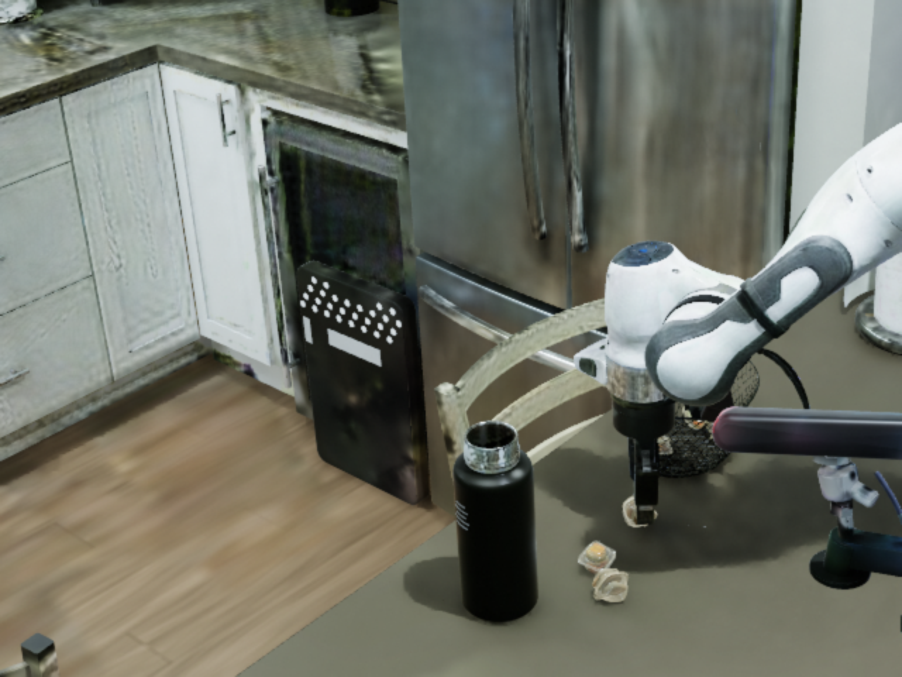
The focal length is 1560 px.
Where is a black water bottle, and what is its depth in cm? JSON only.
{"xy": [505, 498], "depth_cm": 170.4}
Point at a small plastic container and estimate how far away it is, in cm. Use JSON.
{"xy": [603, 584], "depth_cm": 179.5}
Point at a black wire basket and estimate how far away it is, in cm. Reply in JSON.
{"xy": [715, 464], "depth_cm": 204.0}
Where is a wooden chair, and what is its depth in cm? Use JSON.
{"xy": [455, 412], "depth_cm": 217.9}
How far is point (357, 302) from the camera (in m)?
3.423
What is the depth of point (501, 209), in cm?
294.0
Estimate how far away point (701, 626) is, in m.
1.763
